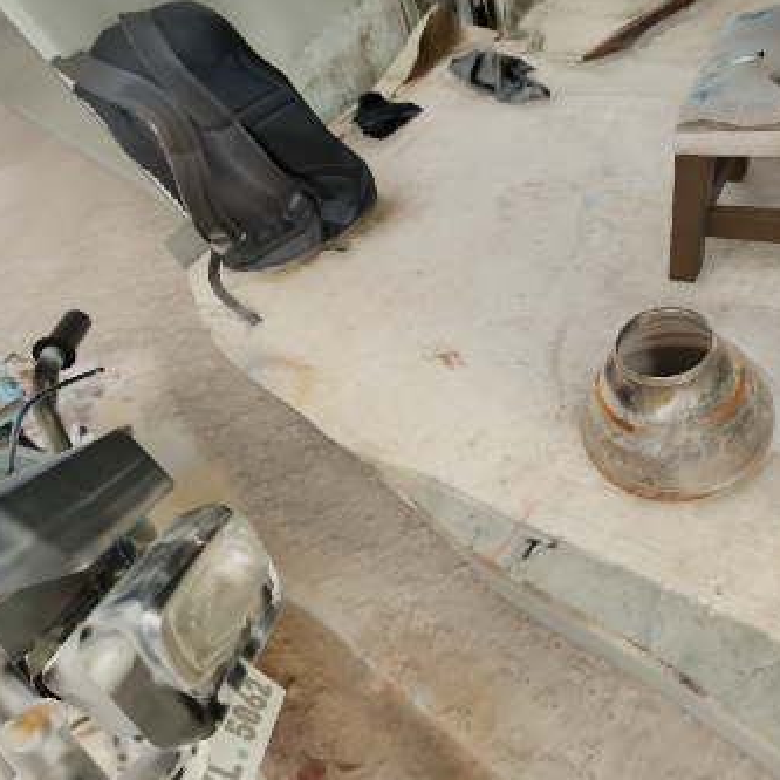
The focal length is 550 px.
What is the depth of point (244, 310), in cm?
119.7
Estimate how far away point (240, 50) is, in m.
1.075
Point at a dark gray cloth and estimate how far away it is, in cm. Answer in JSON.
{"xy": [471, 66], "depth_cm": 137.2}
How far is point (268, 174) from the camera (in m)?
1.062
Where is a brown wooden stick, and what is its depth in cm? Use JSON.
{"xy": [619, 40], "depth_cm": 132.9}
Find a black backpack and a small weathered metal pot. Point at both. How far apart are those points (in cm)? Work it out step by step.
Black backpack: at (289, 207), depth ≈ 109.1 cm
Small weathered metal pot: at (642, 434), depth ≈ 67.2 cm
Gap in the image plane ≈ 71.9 cm
Depth gap = 109.1 - 67.2 = 41.9 cm
Straight-line distance = √(gap in the image plane² + depth gap²) = √(71.9² + 41.9²) = 83.2 cm
